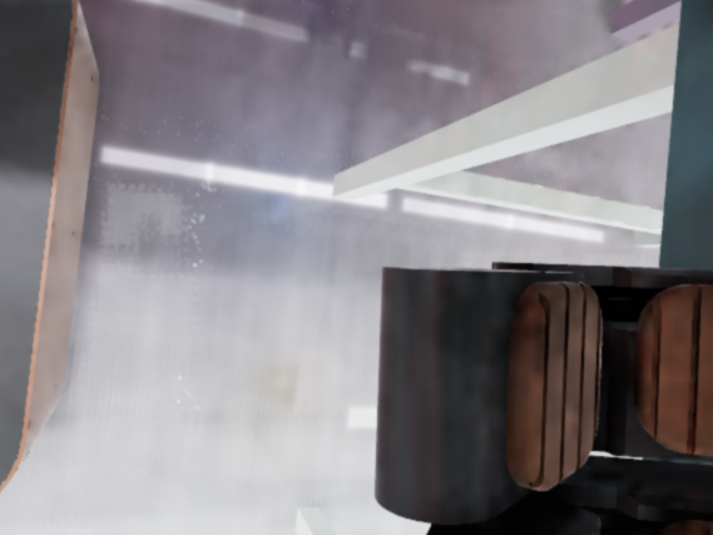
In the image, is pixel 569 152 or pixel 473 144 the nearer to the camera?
pixel 473 144

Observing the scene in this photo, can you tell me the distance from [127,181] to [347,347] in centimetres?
35.2

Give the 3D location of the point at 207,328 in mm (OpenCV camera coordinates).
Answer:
(-188, 78, 774)

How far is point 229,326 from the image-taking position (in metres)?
0.78

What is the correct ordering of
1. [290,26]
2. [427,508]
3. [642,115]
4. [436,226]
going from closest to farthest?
1. [427,508]
2. [642,115]
3. [290,26]
4. [436,226]

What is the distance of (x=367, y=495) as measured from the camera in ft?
2.78

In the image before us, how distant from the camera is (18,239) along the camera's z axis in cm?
46.9

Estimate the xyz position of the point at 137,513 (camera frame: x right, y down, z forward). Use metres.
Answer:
(-0.266, 0.300, 0.752)

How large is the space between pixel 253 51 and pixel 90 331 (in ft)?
1.32

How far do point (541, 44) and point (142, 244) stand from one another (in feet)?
2.19

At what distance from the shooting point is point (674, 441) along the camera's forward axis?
2.33 inches

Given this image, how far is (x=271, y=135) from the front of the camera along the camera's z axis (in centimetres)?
79.6

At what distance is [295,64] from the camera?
0.80 metres

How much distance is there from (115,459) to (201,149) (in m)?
0.39

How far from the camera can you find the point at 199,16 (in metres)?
0.77

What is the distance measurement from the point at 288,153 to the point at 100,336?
1.062 ft

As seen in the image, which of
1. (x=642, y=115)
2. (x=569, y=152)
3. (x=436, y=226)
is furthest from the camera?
(x=569, y=152)

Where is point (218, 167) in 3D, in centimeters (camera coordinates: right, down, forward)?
(-17.4, -12.8, 77.5)

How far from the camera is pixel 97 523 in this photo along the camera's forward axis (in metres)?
0.74

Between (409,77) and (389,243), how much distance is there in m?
0.24

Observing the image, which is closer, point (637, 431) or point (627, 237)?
point (637, 431)

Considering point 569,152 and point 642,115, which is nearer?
point 642,115

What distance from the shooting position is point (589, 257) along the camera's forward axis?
965 millimetres
